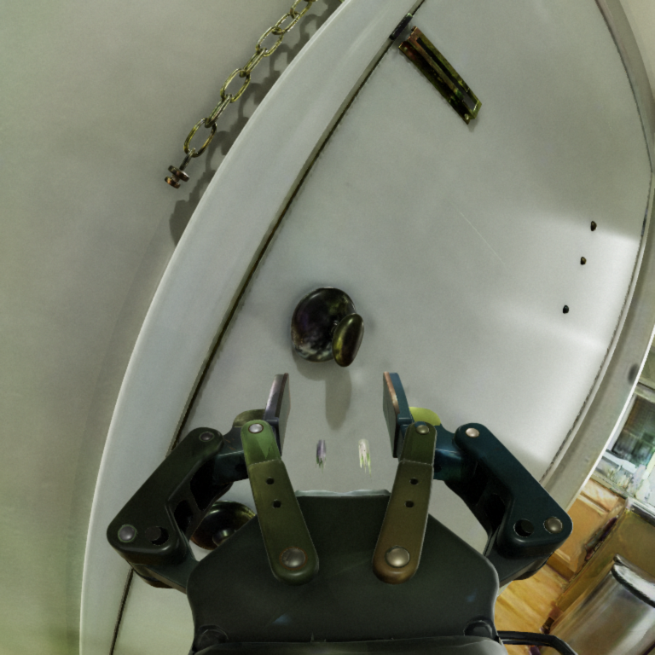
1. From where this photo was taken, how far away is the door chain seen at (227, 100)?
A) 14 cm
B) 26 cm
A)
2. How far does the point at (352, 412) lie from the point of view of this shot?
A) 47 cm
B) 28 cm
B)
3. Tell me how far into the scene the point at (324, 441) sits, measured from the camera.
A) 16 cm
B) 5 cm
C) 3 cm
D) 9 cm
D)
4. distance camera the point at (39, 352)
A) 15 cm
B) 9 cm
C) 5 cm
A)
5. Between the point at (472, 519) and the point at (228, 66), which is nearer the lens?
A) the point at (228, 66)
B) the point at (472, 519)
A)
6. i need the depth for the point at (348, 18)
A) 16 cm
B) 10 cm
A)
7. What distance separates the point at (134, 134) from the camera?
A) 26 cm
B) 14 cm
C) 46 cm
B)
